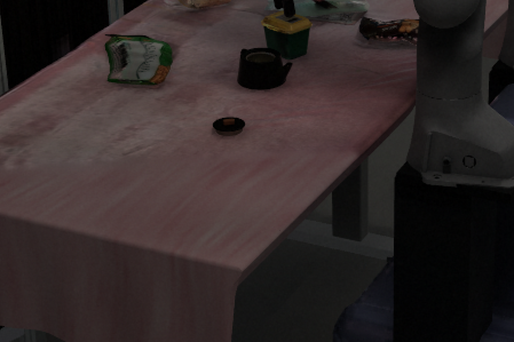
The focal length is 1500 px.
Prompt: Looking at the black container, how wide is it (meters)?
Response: Approximately 0.10m

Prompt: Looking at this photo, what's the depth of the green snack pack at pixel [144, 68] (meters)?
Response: Approximately 2.93m

